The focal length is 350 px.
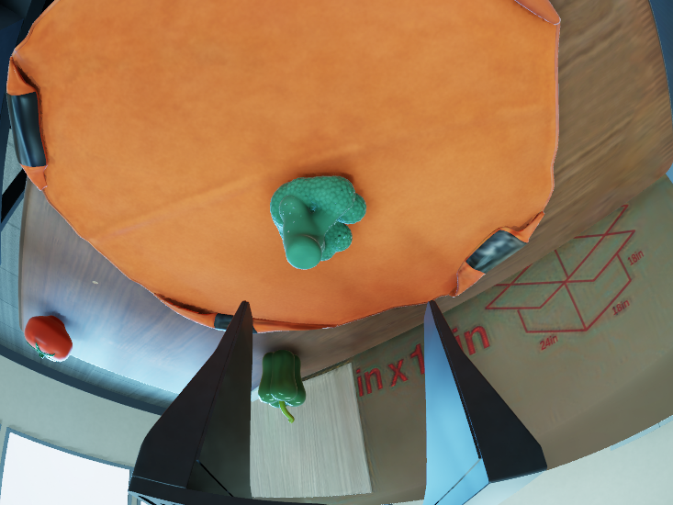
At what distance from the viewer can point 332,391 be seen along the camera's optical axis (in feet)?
1.232

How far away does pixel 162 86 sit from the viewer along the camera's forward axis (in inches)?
5.24

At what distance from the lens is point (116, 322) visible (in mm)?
293

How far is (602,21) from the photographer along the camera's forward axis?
0.362ft

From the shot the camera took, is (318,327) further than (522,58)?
Yes

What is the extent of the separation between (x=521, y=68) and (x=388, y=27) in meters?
0.070

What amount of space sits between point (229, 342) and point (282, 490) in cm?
37.1

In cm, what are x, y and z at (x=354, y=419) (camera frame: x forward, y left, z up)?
(34.0, -1.9, -17.8)

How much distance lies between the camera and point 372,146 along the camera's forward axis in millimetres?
167

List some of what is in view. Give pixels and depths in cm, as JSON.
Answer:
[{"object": "red tomato", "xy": [51, 335], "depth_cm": 25.5}, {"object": "green broccoli", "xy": [318, 233], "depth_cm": 16.1}, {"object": "green bell pepper", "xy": [283, 372], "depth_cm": 32.0}]

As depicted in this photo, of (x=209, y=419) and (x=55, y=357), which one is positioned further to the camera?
(x=55, y=357)

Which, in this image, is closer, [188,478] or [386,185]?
[188,478]

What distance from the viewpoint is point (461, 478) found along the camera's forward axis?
93 millimetres

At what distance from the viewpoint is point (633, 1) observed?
0.097 metres

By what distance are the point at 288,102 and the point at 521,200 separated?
0.159 m

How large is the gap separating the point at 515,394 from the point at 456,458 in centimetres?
18.2

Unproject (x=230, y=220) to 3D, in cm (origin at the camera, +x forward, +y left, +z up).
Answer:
(20.1, 6.4, 1.9)

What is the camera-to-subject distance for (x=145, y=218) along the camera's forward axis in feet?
0.629
